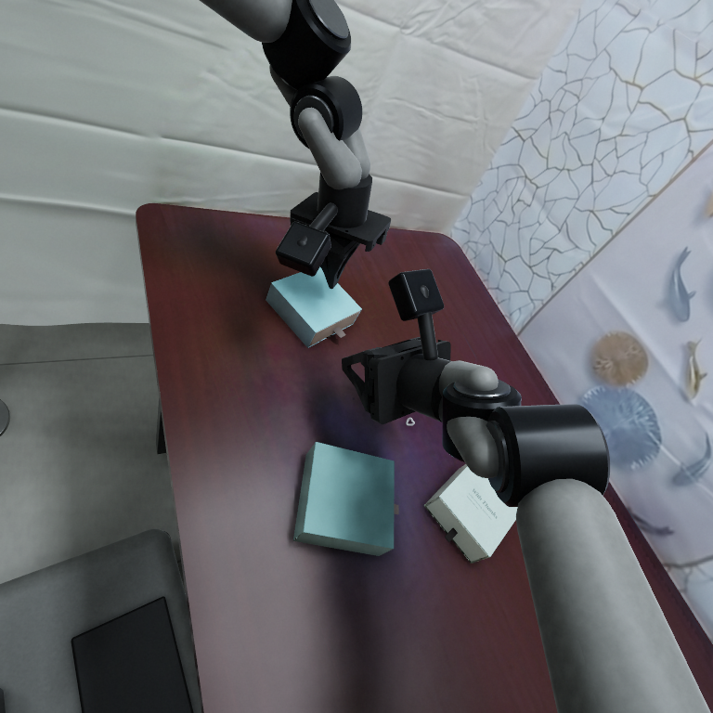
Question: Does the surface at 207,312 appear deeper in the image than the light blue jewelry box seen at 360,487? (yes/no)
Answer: Yes.

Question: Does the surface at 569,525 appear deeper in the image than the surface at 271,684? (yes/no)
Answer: No.

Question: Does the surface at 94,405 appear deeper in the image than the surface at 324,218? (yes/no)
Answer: Yes.

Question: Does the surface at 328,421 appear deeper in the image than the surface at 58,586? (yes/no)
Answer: No.

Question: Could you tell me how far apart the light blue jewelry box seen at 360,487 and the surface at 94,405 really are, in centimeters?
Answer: 99.2

